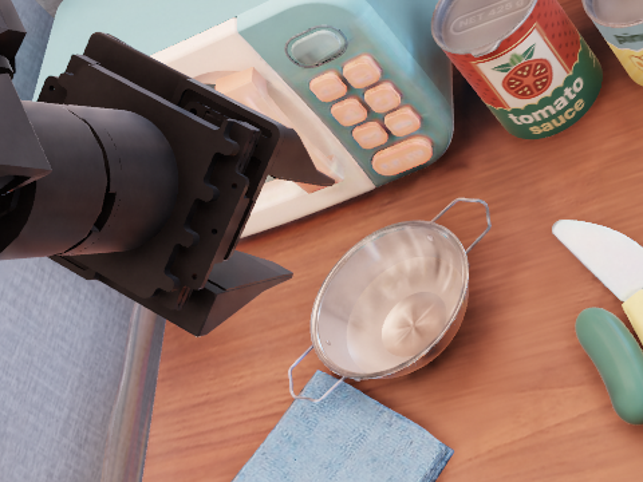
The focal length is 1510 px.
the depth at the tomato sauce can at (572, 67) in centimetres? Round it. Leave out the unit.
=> 82
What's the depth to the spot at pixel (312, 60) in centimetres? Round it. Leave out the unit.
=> 81
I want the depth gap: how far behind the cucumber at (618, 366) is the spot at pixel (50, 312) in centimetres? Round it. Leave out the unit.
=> 22
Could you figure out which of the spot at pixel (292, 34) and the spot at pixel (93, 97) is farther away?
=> spot at pixel (292, 34)
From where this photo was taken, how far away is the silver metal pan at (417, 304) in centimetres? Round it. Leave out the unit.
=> 83
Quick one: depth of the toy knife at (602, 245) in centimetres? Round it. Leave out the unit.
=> 78
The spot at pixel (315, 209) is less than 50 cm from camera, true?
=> no
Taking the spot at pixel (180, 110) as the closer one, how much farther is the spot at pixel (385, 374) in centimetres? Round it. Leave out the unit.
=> 18
